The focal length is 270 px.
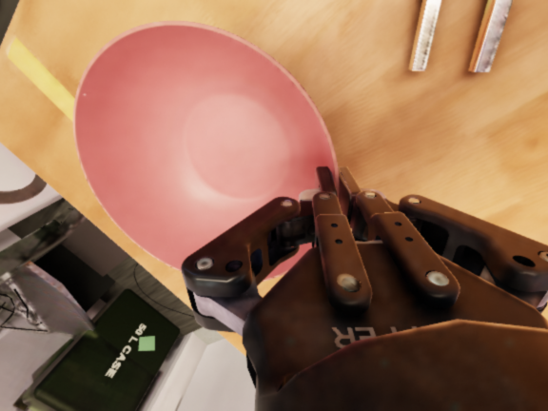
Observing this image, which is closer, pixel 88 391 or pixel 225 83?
pixel 225 83

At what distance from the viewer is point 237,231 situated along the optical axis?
10.3 centimetres

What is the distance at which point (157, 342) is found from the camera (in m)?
1.626

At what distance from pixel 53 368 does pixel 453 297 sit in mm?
1731

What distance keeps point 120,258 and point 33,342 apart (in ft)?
2.019

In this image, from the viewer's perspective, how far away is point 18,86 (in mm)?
273

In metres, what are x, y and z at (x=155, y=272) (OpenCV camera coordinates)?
(-0.158, 0.090, 0.372)

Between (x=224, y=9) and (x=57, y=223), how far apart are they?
174.0cm

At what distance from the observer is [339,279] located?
75 mm

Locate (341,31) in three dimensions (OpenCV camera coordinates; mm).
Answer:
(48, -123, 190)

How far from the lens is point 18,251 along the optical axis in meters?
1.328

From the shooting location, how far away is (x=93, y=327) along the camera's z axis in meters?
1.431

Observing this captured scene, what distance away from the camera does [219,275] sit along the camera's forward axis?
0.276 ft

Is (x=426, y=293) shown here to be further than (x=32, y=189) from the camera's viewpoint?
No

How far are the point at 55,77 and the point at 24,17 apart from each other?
4.7 centimetres

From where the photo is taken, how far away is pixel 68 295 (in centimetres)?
133.0

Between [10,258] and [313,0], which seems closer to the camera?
[313,0]
